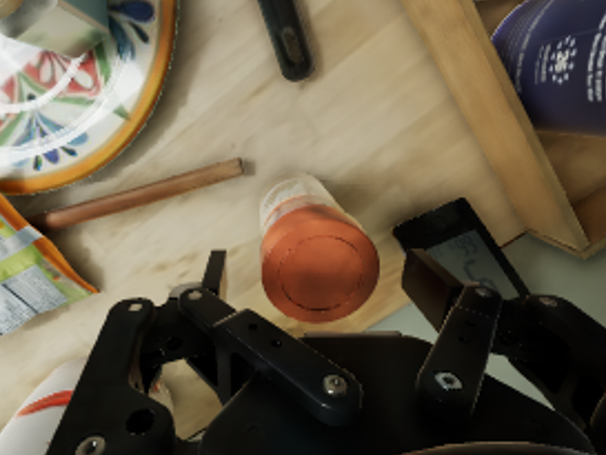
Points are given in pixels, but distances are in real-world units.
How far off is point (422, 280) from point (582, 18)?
0.14m

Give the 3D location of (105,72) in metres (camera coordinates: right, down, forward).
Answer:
(-0.134, -0.102, 0.203)

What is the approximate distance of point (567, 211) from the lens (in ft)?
0.81

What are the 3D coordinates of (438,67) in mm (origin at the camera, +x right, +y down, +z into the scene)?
(87, -111, 248)

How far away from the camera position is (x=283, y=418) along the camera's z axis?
0.235ft

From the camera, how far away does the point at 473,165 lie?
280mm

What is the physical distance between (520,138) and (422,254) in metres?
0.12

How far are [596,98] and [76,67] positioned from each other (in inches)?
11.50

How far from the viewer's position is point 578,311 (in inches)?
4.69

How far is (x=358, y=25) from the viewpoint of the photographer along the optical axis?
0.762ft

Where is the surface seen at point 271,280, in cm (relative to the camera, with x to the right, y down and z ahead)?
(-1.8, 2.5, 15.6)

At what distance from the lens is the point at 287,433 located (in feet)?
0.22

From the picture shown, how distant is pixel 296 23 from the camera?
218 mm

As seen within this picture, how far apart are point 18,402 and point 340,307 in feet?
1.17

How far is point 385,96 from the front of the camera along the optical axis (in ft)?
0.82

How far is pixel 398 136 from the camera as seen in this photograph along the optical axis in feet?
0.86
